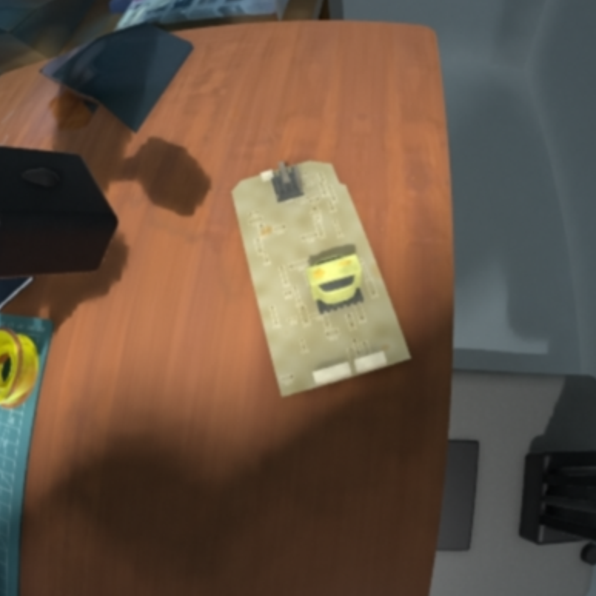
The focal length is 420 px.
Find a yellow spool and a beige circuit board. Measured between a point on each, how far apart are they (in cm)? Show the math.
Yellow spool: pixel (19, 353), depth ≈ 20.6 cm
Beige circuit board: pixel (345, 311), depth ≈ 21.4 cm
Offset in the image plane ≈ 19.0 cm
Depth offset = 21.4 - 20.6 = 0.8 cm
Straight-line distance = √(offset in the image plane² + depth offset²) = √(19.0² + 0.8²) = 19.0 cm
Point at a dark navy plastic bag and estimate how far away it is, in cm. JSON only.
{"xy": [128, 80], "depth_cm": 29.5}
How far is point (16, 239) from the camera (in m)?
0.090
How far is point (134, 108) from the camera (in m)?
0.285
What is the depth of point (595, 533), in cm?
38.4
